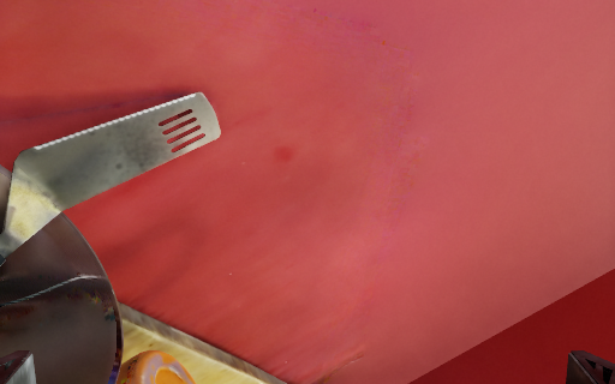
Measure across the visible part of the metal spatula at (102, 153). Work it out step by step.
Actual size ~ 14.2 cm
Endpoints: (6, 211), (204, 94)
Size in pixels = sqrt((204 - 6)**2 + (211 - 94)**2) = 230 px
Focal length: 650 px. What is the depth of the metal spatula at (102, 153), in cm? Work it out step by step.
Depth = focal length * actual size / size in pixels = 650 * 14.2 / 230 = 40.1 cm
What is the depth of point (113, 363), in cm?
38.2
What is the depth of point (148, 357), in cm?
49.6
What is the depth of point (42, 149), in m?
0.396
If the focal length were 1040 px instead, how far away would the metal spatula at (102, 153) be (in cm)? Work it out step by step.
Depth = focal length * actual size / size in pixels = 1040 * 14.2 / 230 = 64.2 cm
